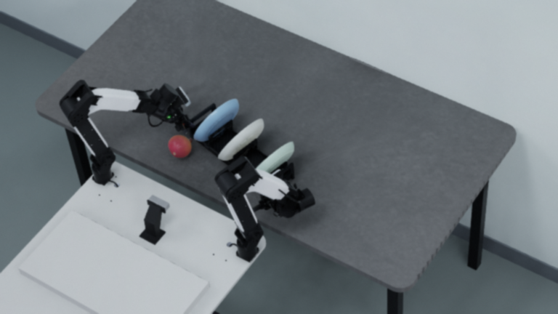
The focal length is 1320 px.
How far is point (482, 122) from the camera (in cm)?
452.8
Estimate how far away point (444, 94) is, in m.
4.61
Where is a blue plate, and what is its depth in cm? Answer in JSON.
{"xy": [224, 113], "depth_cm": 440.0}
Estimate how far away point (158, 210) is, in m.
4.24
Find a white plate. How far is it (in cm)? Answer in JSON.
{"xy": [244, 134], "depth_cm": 432.5}
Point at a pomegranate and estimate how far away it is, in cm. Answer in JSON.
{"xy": [182, 150], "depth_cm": 446.2}
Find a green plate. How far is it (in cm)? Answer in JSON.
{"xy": [273, 160], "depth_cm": 425.5}
